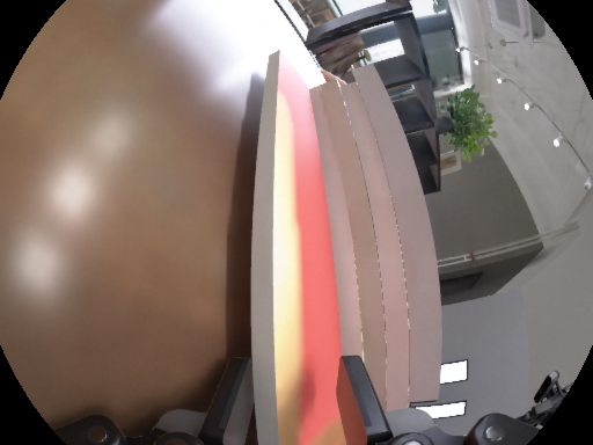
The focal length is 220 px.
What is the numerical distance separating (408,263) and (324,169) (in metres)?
0.072

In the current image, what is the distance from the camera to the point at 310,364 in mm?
75

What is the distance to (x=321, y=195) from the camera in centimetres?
12.0

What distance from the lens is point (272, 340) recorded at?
61 mm

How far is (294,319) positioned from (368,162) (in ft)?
0.294

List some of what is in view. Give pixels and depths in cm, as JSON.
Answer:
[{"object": "thin book", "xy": [351, 166], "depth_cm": 11.9}, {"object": "red book", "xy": [290, 194], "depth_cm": 8.9}]

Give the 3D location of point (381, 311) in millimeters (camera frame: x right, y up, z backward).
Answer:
(43, -45, -99)

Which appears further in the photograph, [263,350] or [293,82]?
[293,82]

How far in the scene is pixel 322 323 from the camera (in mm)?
91

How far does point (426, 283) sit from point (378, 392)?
66mm

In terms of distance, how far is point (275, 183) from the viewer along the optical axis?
0.080 meters

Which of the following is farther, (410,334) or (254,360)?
(410,334)

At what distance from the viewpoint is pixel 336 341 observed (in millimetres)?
100

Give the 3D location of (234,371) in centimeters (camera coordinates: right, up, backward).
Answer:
(-1.9, -4.6, -5.6)

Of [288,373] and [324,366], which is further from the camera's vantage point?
[324,366]

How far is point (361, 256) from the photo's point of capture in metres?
0.109

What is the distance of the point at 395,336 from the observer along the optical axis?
0.305 feet

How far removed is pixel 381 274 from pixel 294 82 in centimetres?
12.7
